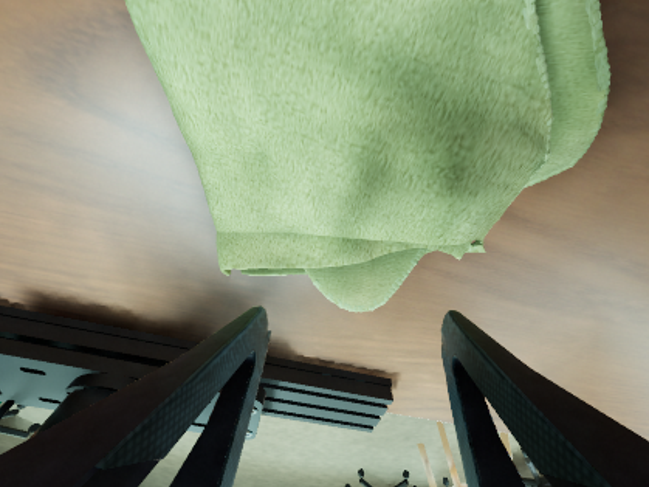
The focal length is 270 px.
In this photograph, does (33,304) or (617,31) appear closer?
(617,31)

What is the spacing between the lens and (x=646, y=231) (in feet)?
0.452

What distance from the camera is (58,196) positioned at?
0.172 metres

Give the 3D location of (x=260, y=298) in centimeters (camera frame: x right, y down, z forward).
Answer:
(-4.3, 4.0, 20.0)

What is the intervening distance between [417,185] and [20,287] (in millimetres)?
283

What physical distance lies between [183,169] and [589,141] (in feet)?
0.618

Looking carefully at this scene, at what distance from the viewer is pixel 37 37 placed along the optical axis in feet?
0.422

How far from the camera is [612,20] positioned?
9.6cm

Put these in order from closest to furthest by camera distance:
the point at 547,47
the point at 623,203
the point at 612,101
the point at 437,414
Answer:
the point at 547,47 → the point at 612,101 → the point at 623,203 → the point at 437,414

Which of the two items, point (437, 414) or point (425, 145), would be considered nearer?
point (425, 145)

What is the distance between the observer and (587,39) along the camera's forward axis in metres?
0.079

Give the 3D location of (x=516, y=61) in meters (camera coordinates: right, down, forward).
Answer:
(0.059, -0.055, 0.077)

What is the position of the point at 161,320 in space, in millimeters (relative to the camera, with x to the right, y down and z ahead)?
(-123, 59, 224)

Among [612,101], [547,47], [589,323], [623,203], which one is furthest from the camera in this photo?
[589,323]

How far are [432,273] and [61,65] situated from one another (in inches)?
8.48

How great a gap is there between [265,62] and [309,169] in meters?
0.039

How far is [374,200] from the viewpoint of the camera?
10.7 cm

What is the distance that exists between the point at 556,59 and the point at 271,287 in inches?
7.19

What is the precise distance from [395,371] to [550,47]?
232mm

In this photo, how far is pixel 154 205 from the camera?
168 mm

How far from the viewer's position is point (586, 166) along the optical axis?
0.408 feet

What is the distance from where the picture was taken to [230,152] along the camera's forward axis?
0.413 ft
